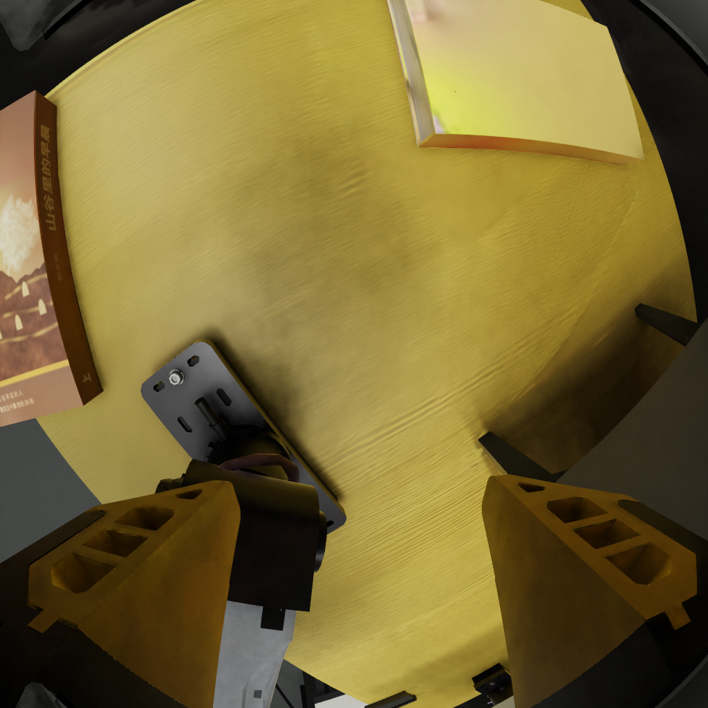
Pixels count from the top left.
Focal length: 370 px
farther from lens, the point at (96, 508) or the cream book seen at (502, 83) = cream book seen at (502, 83)
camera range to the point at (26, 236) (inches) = 7.4
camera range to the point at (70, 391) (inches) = 8.7
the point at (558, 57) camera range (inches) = 9.1
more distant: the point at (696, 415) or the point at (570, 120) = point at (570, 120)
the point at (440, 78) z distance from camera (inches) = 8.7
